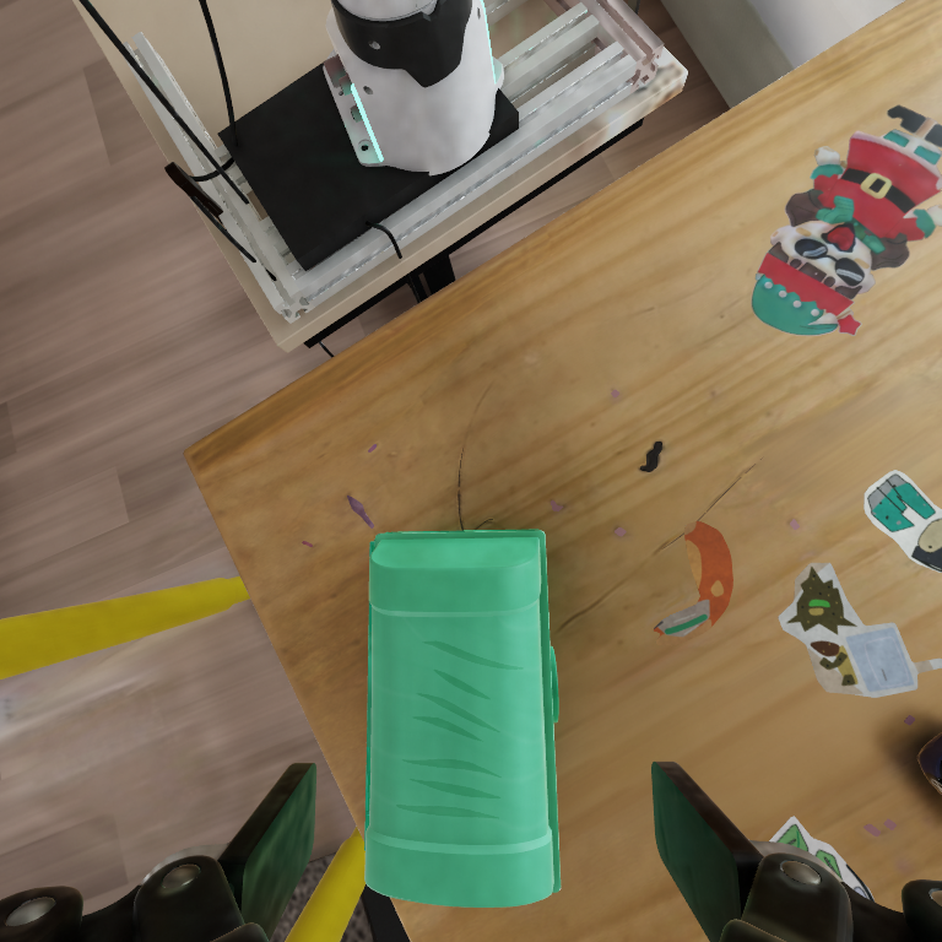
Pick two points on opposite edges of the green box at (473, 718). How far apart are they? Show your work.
Real span ≈ 7.6 cm
Opposite edges: (367, 718), (558, 718)
Apparent span = 558 - 367 = 191 px
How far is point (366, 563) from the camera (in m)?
0.27
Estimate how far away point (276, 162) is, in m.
0.51
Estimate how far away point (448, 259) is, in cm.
100.4
